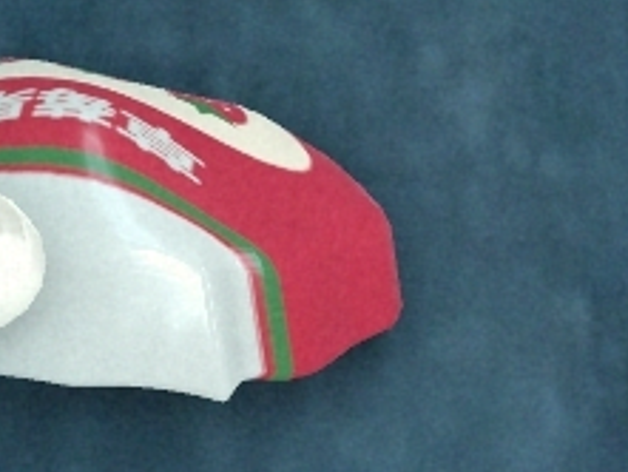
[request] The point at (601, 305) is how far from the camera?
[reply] approximately 0.218 m
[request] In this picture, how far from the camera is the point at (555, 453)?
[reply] approximately 0.204 m
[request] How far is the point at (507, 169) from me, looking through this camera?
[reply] approximately 0.227 m
